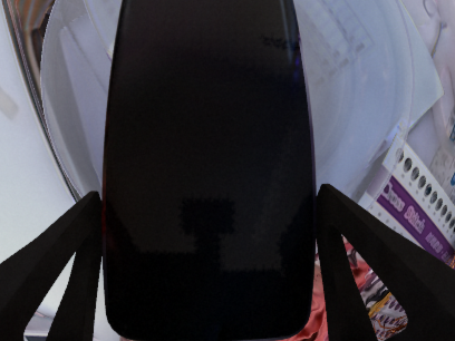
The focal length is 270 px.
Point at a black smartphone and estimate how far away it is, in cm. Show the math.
Pixel: (182, 91)
Edges: (103, 153), (314, 153)
Size in pixels = 314 - 103 = 211 px
Physical size ~ 8.0 cm
Distance = focal length * physical size / size in pixels = 270 * 8.0 / 211 = 10.2 cm
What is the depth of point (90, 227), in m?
0.09
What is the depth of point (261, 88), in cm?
10.0
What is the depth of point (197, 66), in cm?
10.2
